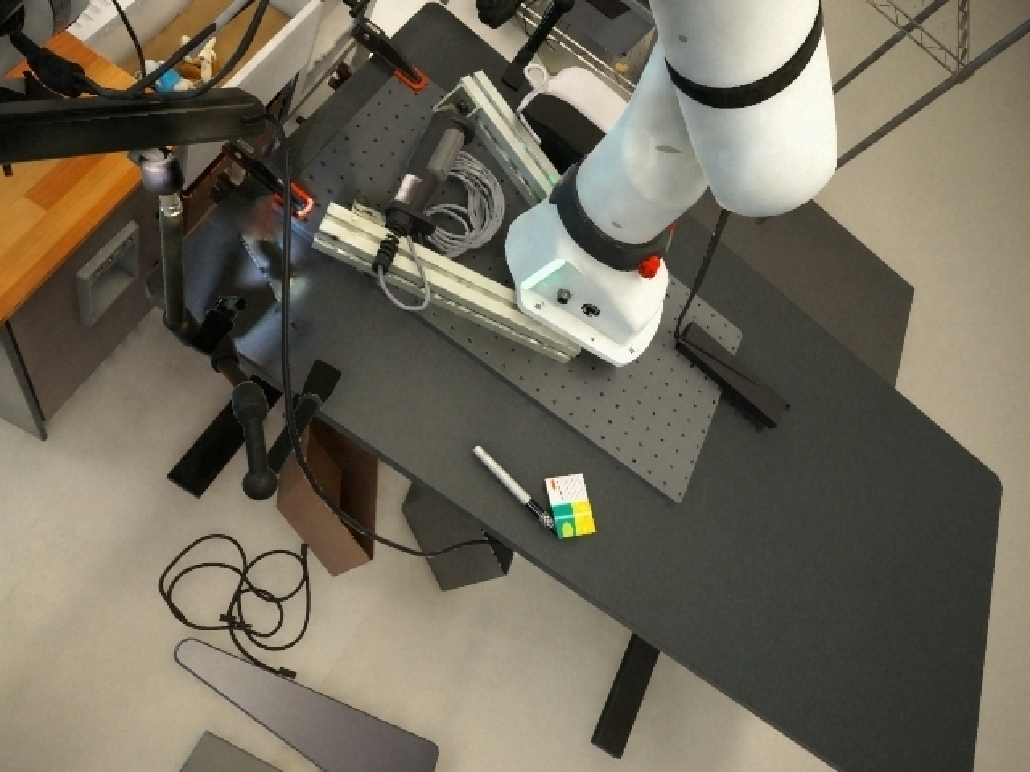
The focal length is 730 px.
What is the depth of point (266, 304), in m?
0.775
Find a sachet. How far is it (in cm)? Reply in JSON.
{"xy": [565, 504], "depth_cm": 84.8}
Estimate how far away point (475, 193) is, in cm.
92.1
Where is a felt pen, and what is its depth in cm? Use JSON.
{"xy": [539, 515], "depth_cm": 82.7}
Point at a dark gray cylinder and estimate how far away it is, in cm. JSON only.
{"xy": [409, 201], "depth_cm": 83.9}
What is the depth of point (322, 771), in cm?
130.6
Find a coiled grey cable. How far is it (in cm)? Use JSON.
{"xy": [477, 238], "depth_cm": 89.7}
